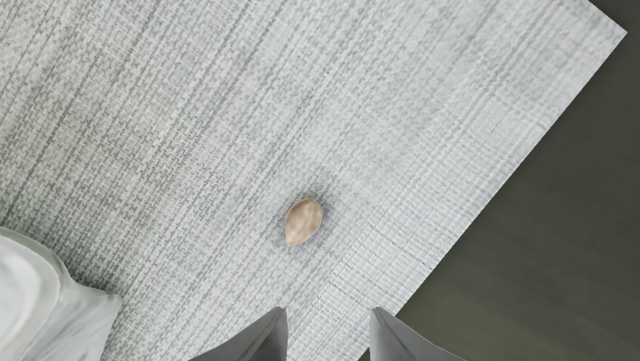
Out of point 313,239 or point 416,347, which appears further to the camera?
point 313,239

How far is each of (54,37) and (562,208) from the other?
0.20 metres

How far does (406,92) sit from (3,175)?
15.5 cm

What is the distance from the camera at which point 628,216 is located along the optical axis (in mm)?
176

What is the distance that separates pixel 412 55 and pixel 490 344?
0.411ft

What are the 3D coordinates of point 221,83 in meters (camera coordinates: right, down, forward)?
(-0.036, -0.035, 0.165)

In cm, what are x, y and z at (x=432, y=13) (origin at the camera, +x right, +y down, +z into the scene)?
(4.0, -5.9, 16.1)

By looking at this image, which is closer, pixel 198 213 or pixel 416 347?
pixel 416 347

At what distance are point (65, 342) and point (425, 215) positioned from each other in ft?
0.48

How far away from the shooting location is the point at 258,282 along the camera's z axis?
18.0 centimetres

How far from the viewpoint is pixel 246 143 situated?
0.555ft

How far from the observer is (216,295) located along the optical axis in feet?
0.59

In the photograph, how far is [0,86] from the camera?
16.5 cm

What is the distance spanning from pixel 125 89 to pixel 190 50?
28mm

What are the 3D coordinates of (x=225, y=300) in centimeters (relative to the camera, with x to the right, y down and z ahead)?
(-3.9, 5.0, 18.1)

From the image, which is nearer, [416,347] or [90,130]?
[416,347]

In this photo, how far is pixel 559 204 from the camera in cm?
17.5

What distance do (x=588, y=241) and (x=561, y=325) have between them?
0.04m

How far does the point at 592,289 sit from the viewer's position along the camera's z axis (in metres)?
0.18

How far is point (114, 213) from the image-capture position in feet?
0.57

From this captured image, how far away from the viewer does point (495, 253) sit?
179 mm
